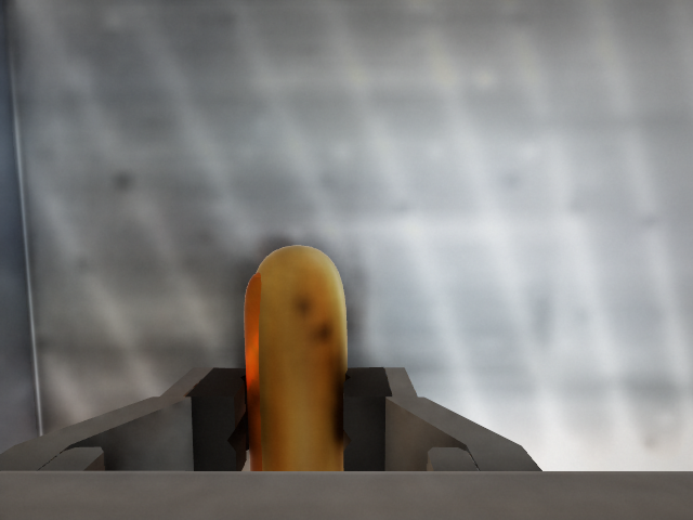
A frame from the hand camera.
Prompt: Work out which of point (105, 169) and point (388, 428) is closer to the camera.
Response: point (388, 428)

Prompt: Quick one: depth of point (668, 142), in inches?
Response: 3.8

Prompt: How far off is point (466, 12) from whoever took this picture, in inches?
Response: 3.6

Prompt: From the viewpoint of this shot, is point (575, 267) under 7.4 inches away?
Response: yep

